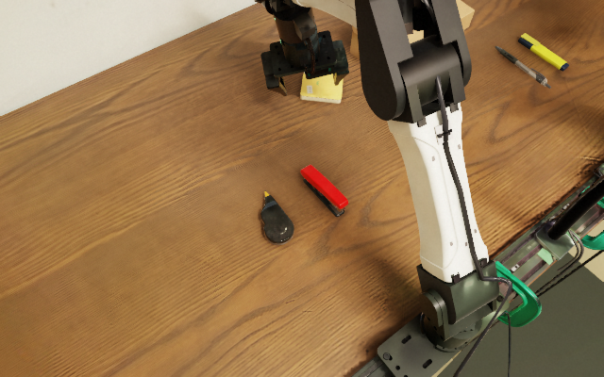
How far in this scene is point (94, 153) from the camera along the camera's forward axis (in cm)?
83.4

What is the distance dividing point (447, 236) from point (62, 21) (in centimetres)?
74.2

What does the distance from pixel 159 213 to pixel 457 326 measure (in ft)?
1.602

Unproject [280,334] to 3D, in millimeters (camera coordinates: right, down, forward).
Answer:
(-31, 211, 677)

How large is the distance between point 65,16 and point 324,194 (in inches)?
21.60

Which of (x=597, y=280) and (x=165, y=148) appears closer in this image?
(x=165, y=148)

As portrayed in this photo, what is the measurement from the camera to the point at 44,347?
2.160ft

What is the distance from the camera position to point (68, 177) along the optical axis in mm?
806

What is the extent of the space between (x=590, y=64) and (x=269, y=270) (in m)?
0.810

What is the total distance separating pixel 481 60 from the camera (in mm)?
984

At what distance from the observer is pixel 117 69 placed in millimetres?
943

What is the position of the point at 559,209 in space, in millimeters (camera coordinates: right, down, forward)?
(428, 35, 777)

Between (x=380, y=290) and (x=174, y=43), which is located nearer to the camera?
(x=380, y=290)

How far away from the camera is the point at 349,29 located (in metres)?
1.024

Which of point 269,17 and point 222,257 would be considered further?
point 269,17

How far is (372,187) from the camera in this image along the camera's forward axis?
0.812m

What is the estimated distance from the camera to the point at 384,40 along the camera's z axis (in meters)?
0.422
